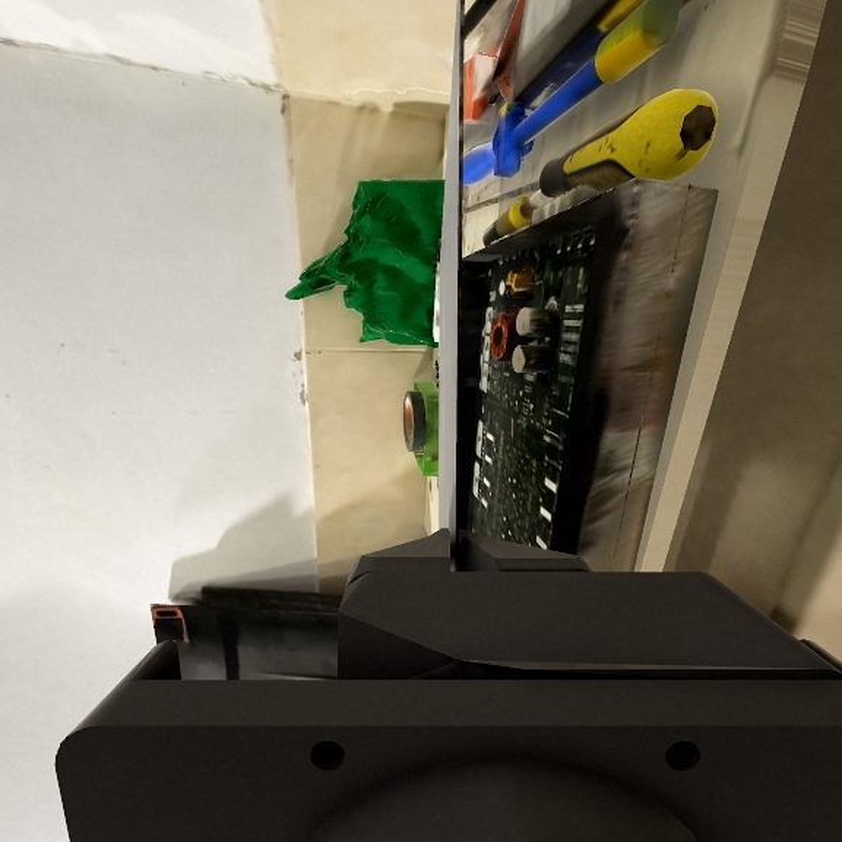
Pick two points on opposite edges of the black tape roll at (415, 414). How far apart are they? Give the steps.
Real size ≈ 10.3 cm
Edges: (415, 390), (415, 451)
Size in pixels = 451 - 390 = 61 px
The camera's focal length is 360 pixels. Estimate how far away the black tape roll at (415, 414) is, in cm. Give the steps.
Distance from the camera = focal length · real size / size in pixels = 360 · 10.3 / 61 = 60.8 cm
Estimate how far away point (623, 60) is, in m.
0.18
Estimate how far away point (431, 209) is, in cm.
52.8
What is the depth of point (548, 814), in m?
0.04
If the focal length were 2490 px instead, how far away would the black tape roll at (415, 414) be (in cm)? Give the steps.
Distance from the camera = focal length · real size / size in pixels = 2490 · 10.3 / 61 = 420.4 cm
